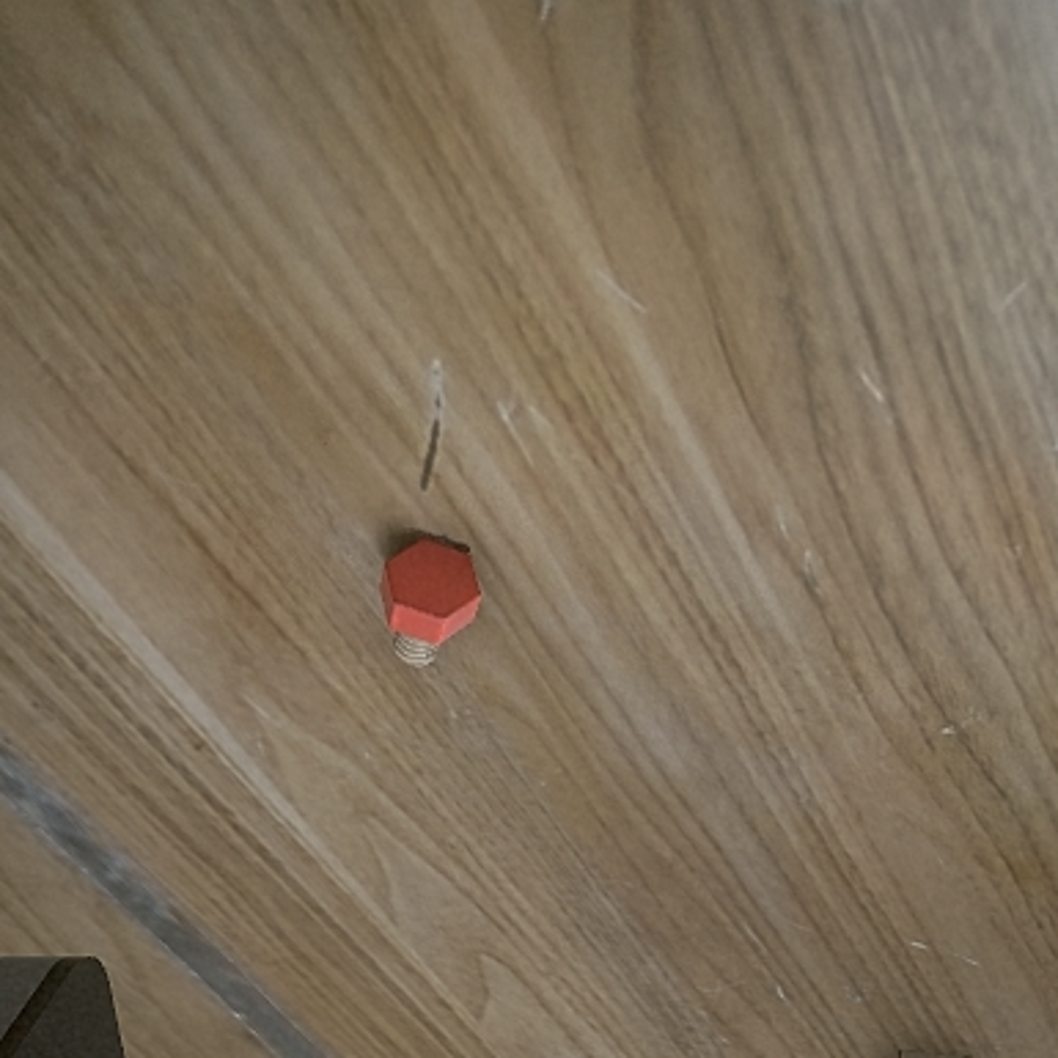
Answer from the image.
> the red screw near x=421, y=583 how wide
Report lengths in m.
Approximately 0.024 m.
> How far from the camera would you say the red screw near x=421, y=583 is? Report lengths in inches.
Approximately 13.0 in.
